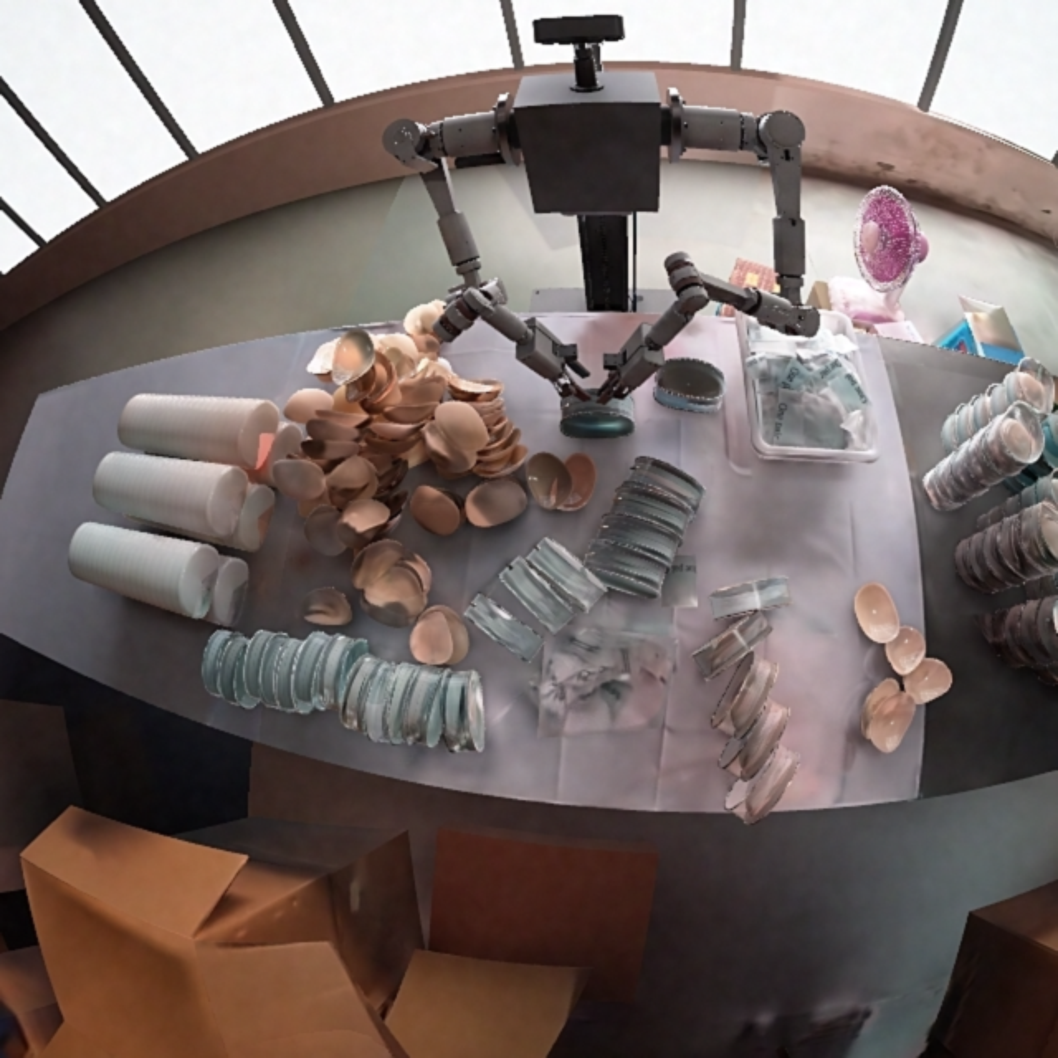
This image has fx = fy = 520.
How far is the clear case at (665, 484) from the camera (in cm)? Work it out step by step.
Physical size ≈ 15.1 cm
Edges: (633, 466), (699, 504)
Size in pixels = √((699 - 633)² + (504 - 466)²) = 76 px
Depth = focal length × physical size / size in pixels = 520 × 15.1 / 76 = 103.3 cm
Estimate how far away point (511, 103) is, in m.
0.797
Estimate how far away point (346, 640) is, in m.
0.995
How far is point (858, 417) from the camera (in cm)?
92.5
